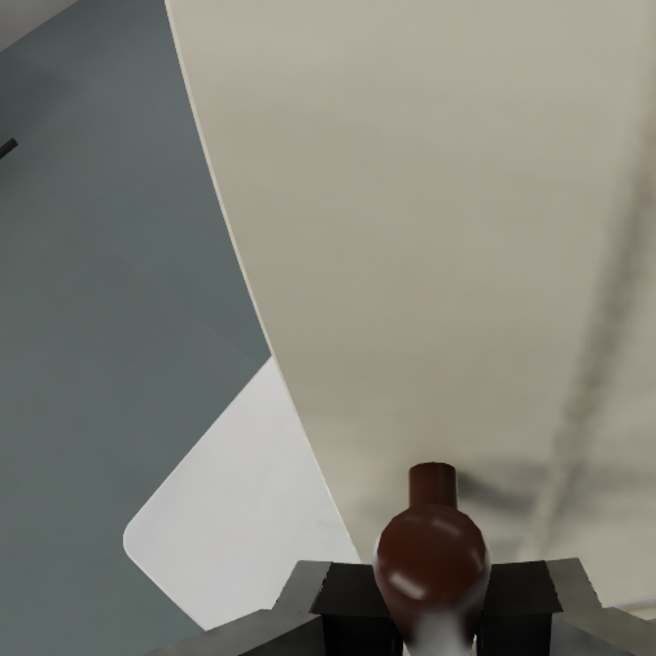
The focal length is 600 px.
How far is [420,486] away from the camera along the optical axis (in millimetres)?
73

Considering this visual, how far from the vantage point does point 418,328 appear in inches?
2.11

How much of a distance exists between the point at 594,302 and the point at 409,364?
0.061ft

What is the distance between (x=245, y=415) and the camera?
26.88 inches

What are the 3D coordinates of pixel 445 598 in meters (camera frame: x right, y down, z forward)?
(0.009, 0.023, 0.047)

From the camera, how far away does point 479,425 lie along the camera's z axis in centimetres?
6.7

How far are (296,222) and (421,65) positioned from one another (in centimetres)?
1.6

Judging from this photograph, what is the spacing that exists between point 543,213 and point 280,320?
2.5 cm

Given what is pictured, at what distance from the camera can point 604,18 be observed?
2.9cm

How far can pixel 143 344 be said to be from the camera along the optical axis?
1977 millimetres

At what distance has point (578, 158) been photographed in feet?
0.12

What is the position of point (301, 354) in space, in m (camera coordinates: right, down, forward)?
(-0.003, 0.003, 0.058)

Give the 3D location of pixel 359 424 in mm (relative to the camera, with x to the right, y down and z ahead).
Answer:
(3, 11, 68)

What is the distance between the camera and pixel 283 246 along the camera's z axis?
47mm

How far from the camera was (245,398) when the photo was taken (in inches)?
27.41
